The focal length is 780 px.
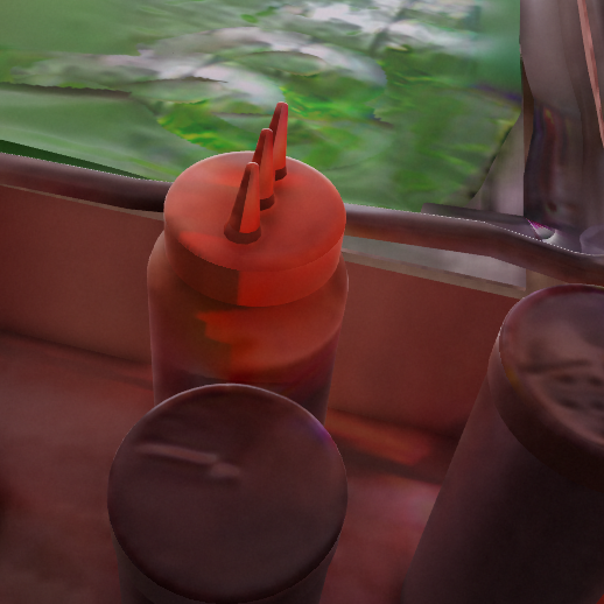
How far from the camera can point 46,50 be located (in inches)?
15.21

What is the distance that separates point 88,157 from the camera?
0.310 m

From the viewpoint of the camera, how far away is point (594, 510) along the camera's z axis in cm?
21.3

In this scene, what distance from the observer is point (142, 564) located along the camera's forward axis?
205mm

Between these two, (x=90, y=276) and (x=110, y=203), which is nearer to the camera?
(x=110, y=203)

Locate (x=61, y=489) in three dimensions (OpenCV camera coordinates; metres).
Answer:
(-0.105, 0.080, 0.351)

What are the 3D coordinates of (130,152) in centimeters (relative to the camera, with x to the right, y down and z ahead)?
(-7.2, -6.3, 32.1)

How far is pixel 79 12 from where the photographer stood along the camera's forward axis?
42.2cm

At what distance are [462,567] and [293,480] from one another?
76 mm

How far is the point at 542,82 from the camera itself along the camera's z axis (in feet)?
1.356

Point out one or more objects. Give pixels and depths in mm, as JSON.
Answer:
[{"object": "seasoning shaker", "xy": [491, 581], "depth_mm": 256}]

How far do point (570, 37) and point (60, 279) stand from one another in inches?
12.64

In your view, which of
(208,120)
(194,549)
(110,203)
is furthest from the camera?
(208,120)

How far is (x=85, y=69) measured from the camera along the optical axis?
0.377m

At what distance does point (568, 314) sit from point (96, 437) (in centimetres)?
23.0

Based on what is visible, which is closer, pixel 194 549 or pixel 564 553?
pixel 194 549

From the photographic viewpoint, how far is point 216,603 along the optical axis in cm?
20.2

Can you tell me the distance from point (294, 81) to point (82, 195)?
0.152 meters
